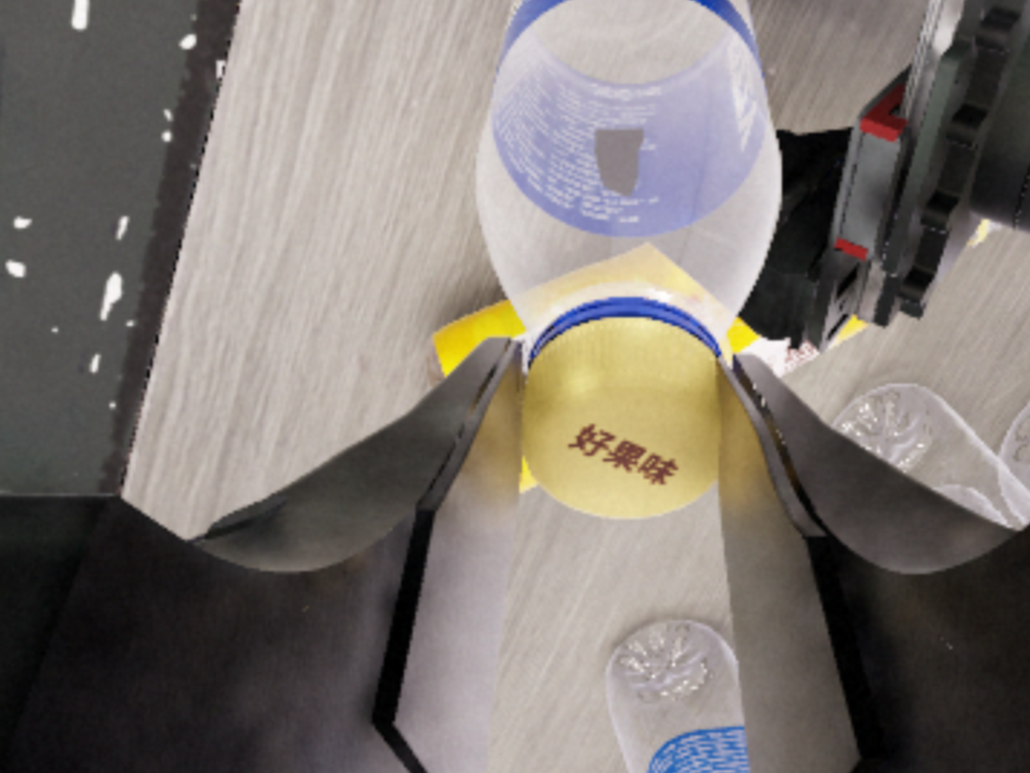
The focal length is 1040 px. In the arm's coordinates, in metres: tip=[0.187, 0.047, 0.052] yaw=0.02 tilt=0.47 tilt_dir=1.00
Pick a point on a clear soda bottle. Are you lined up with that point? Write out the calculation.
Clear soda bottle: at (592, 47)
Spot straight below the gripper: (603, 296)
Gap right in the image ≈ 0.010 m
Gap up in the image ≈ 0.024 m
Image right, in the arm's axes = (cos(yaw), sin(yaw)) = (cos(0.02), sin(0.02)) = (1.000, 0.020)
Image up, in the arm's axes = (-sin(yaw), cos(yaw)) = (-0.020, 1.000)
Move = gap right × image right + gap up × image up = 0.010 × (1.000, 0.020) + 0.024 × (-0.020, 1.000) = (0.010, 0.024) m
Goal = tip + move = (0.187, 0.047) + (0.010, 0.024) = (0.197, 0.071) m
Distance to move = √(0.010² + 0.024²) = 0.026 m
Lined up (within 0.02 m)? 0.026 ≥ 0.02, so no
